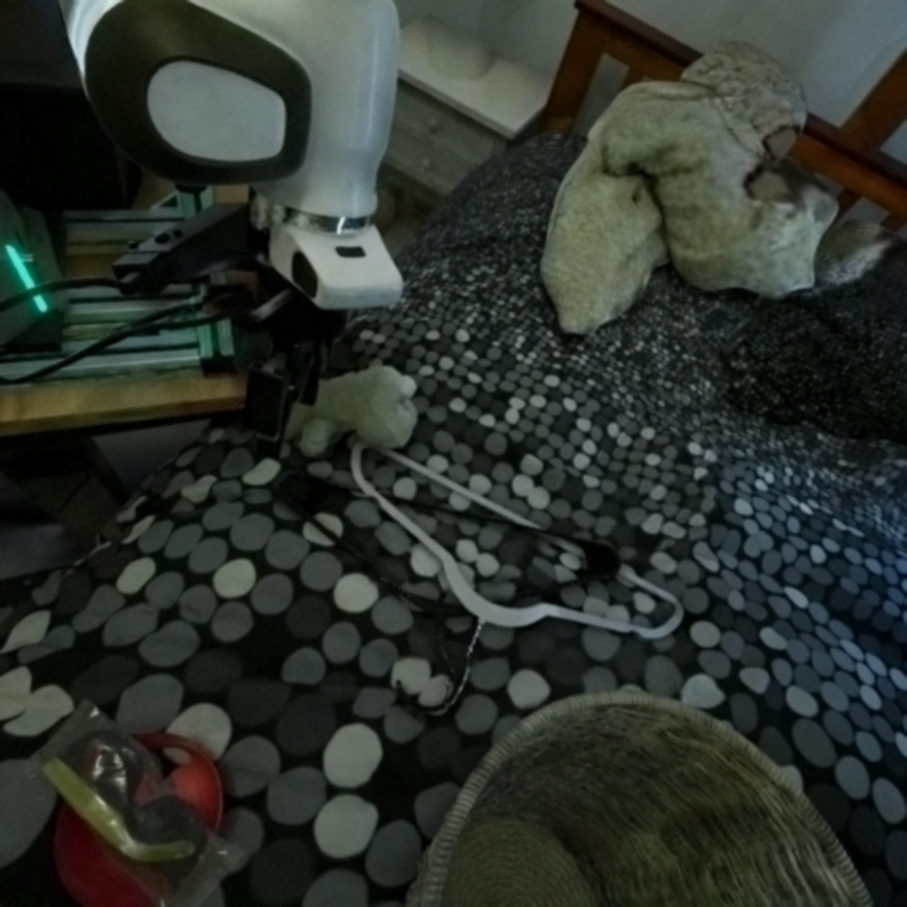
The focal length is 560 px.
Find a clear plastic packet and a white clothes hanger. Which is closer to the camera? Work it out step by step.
Clear plastic packet: at (155, 841), depth ≈ 40.3 cm
White clothes hanger: at (506, 615), depth ≈ 61.1 cm
Depths: 40.3 < 61.1
Answer: clear plastic packet
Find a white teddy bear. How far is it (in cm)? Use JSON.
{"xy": [394, 417], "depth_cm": 65.1}
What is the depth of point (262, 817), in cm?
49.2
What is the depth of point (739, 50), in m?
0.976
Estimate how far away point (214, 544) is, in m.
0.594
